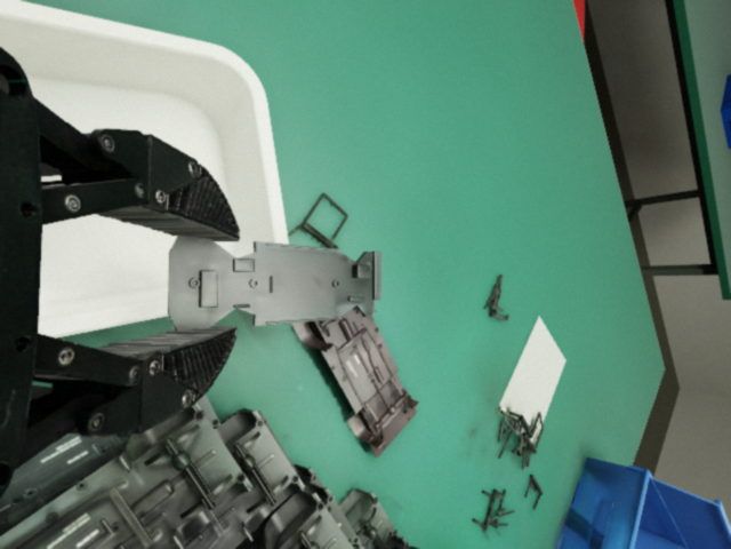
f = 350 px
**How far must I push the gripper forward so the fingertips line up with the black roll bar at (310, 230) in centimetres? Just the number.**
16.2

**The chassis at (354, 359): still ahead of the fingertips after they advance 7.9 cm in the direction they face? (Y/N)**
Y

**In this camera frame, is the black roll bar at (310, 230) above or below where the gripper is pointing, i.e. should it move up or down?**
up

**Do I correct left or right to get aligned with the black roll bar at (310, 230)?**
right

